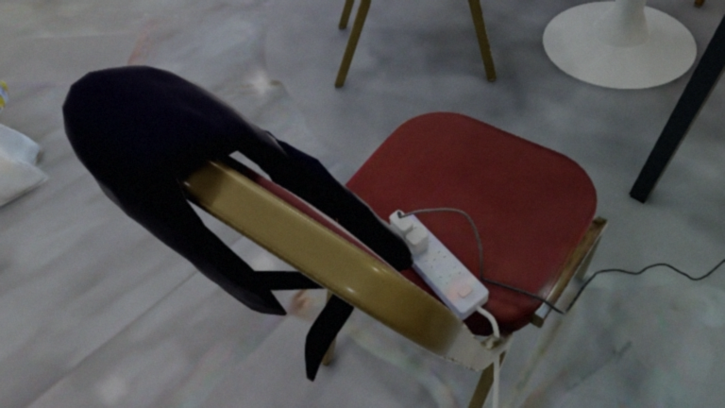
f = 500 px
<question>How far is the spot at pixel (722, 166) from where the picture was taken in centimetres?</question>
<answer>135</answer>
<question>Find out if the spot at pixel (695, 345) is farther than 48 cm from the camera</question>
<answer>Yep</answer>
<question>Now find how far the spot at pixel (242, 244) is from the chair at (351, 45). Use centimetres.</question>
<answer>72</answer>
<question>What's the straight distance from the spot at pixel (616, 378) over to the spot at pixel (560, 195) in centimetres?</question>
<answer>48</answer>
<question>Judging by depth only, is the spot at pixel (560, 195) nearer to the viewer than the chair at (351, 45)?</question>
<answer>Yep</answer>
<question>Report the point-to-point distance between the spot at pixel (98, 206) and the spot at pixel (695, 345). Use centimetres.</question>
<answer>163</answer>
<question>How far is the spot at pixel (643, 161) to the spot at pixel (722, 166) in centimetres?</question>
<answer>20</answer>
